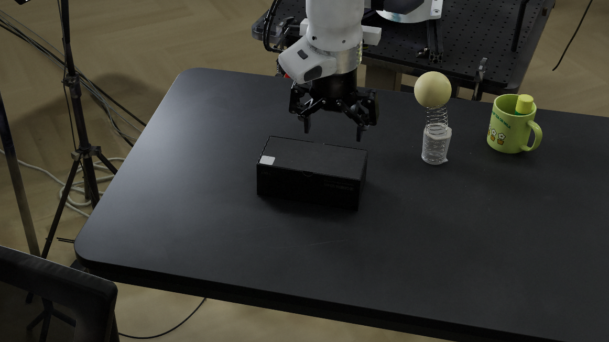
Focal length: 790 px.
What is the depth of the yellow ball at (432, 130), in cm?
164.8
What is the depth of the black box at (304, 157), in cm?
151.7
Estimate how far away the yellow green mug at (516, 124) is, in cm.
161.0
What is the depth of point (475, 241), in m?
1.447
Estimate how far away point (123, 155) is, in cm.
288.0
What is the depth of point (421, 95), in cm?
155.9
